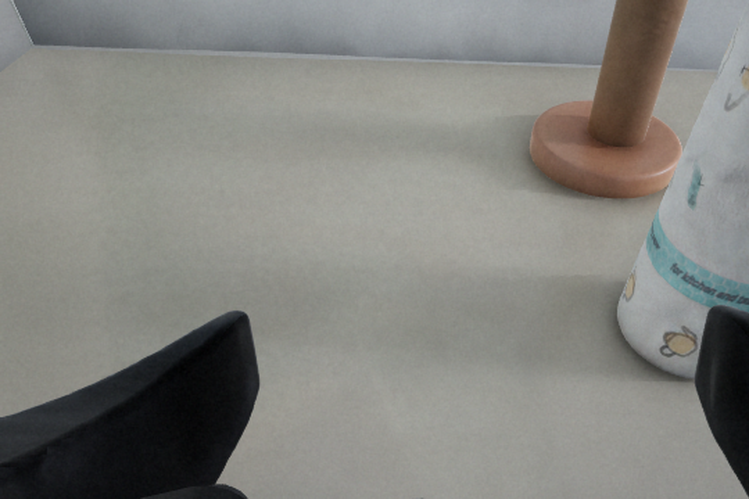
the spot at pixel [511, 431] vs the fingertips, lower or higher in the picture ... lower
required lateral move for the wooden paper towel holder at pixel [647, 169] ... right
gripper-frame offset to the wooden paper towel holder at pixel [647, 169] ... right by 0.144 m, down by 0.041 m and forward by 0.331 m
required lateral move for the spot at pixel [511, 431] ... right
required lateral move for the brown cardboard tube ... right
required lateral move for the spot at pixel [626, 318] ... right
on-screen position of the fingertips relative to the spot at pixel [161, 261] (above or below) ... below
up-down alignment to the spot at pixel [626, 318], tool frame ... down by 0.099 m
